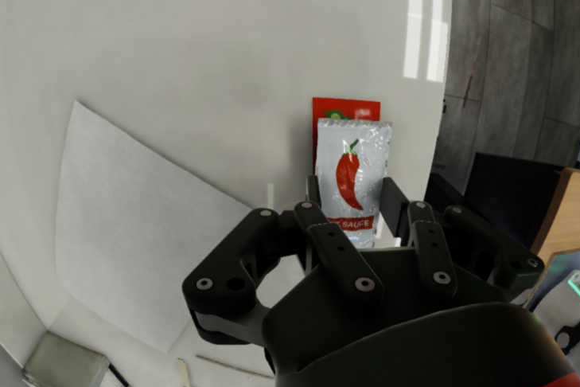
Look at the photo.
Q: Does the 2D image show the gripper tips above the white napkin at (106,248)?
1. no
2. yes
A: 2.
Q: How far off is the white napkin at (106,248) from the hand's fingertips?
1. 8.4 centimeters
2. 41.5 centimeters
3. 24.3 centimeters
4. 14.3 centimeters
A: 3.
